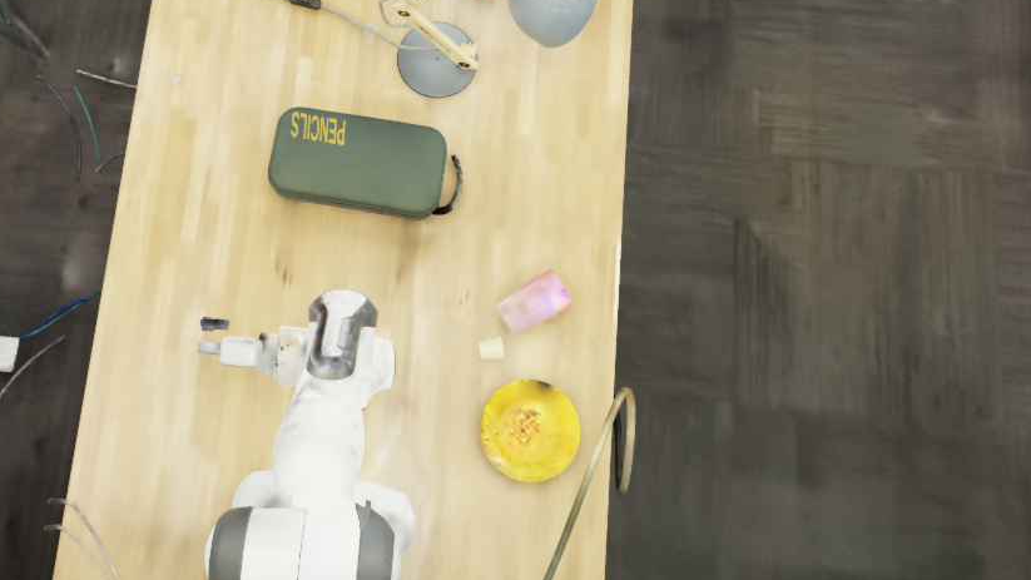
Would the dark green case seen at (308,164) go between two walls 0.09 m apart? Reply YES or NO. NO
Guess how far the yellow plate seen at (549,431) is from the lens. Measure in metres. ~2.1 m
Work out how long the dark green case seen at (308,164) is. Measure in metres. ~0.3 m
Am I right that the yellow plate seen at (549,431) is wider than 0.3 m? Reply YES or NO. NO
Please tell me the depth of the dark green case seen at (308,164) as seen from the camera. Measure in metres. ~2.1 m
